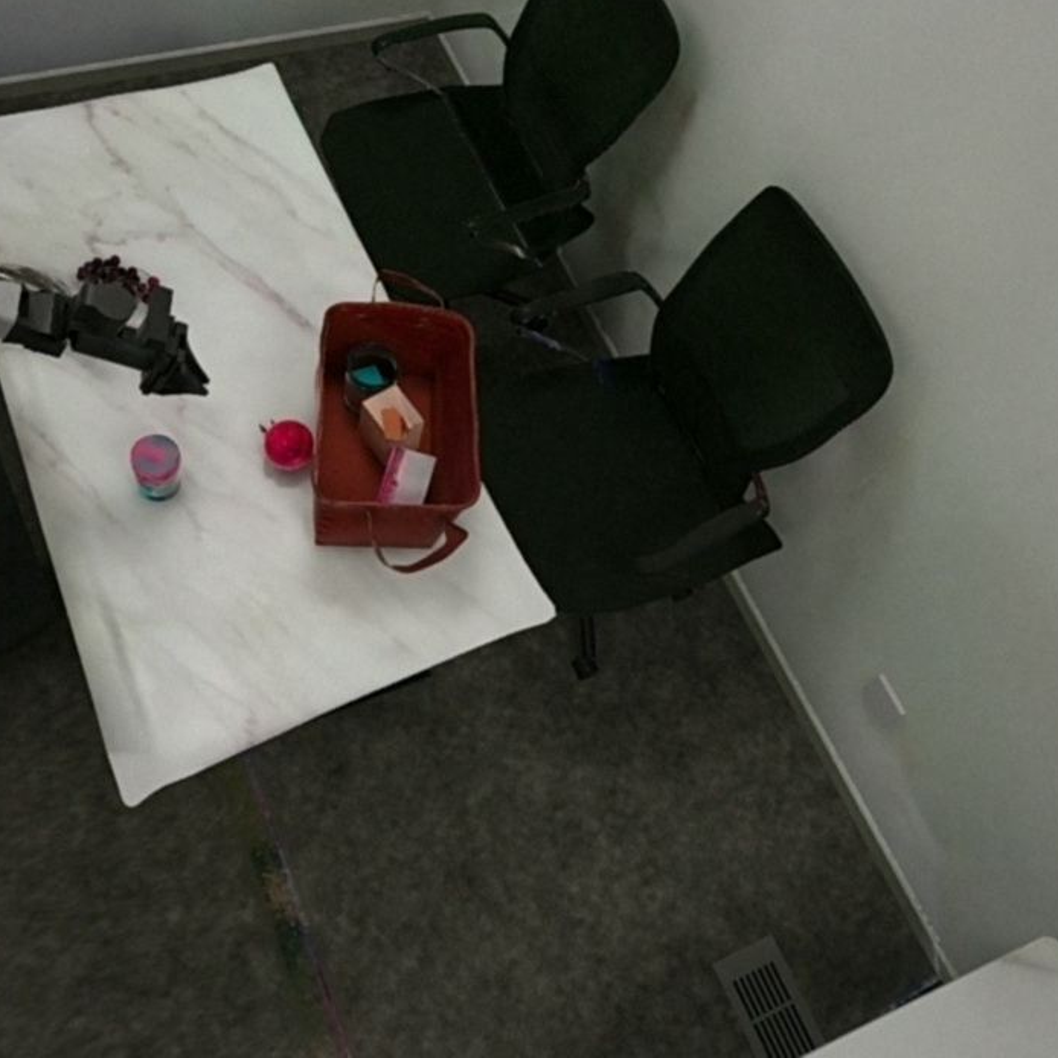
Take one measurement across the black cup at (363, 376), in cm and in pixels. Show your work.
Real size ≈ 11.3 cm
Opposite edges: (343, 393), (393, 351)
Size in the image = √((393 − 343)² + (393 − 351)²) = 65 px
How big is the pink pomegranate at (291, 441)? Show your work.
Real size ≈ 8.0 cm
Opposite edges: (263, 447), (314, 437)
Size in the image = √((314 − 263)² + (447 − 437)²) = 52 px
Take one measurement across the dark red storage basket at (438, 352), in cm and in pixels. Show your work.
Real size ≈ 24.9 cm
Opposite edges: (315, 421), (478, 421)
Size in the image = 478 − 315 = 163 px
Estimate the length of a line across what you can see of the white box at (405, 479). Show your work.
Real size ≈ 6.9 cm
Opposite edges: (385, 474), (428, 486)
Size in the image = √((428 − 385)² + (486 − 474)²) = 45 px
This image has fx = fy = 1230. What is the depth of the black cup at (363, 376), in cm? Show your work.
Distance = focal length × real size ÷ size in the image = 1230 × 11.3 ÷ 65 = 213.8 cm
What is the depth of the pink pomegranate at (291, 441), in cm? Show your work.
Distance = focal length × real size ÷ size in the image = 1230 × 8.0 ÷ 52 = 189.2 cm
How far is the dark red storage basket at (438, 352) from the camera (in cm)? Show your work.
Distance = focal length × real size ÷ size in the image = 1230 × 24.9 ÷ 163 = 187.9 cm
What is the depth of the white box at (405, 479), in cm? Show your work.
Distance = focal length × real size ÷ size in the image = 1230 × 6.9 ÷ 45 = 188.6 cm
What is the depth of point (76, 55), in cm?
314.7
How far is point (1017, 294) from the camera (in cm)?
183.7
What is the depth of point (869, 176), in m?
2.056
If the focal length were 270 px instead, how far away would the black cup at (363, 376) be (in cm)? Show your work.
Distance = focal length × real size ÷ size in the image = 270 × 11.3 ÷ 65 = 46.9 cm
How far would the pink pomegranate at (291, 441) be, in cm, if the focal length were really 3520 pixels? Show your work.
Distance = focal length × real size ÷ size in the image = 3520 × 8.0 ÷ 52 = 541.5 cm
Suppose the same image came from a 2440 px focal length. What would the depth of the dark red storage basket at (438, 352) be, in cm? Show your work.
Distance = focal length × real size ÷ size in the image = 2440 × 24.9 ÷ 163 = 372.7 cm
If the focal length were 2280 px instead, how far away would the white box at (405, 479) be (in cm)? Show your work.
Distance = focal length × real size ÷ size in the image = 2280 × 6.9 ÷ 45 = 349.6 cm
